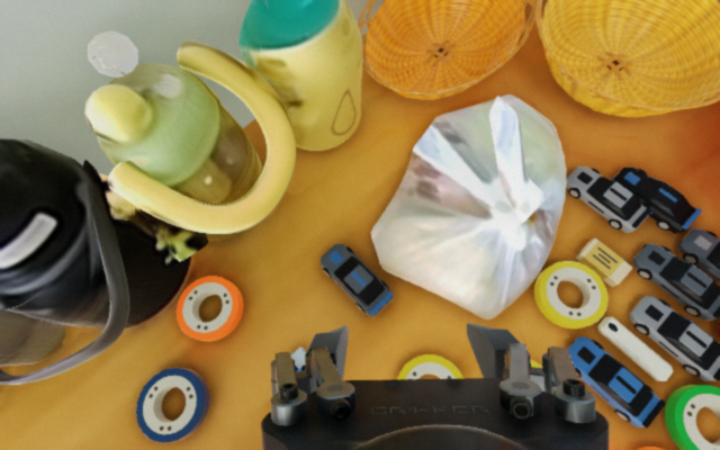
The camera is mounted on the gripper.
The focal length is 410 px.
Only counting the approach direction, the navy tape roll at (197, 407) is forward of the fingertip plane by 0.068 m.
Before approaching the toy car at (595, 359), the arm must first move 0.144 m to the right and 0.046 m down.
The distance separating the orange tape roll at (208, 330) from the fingertips is 0.181 m.
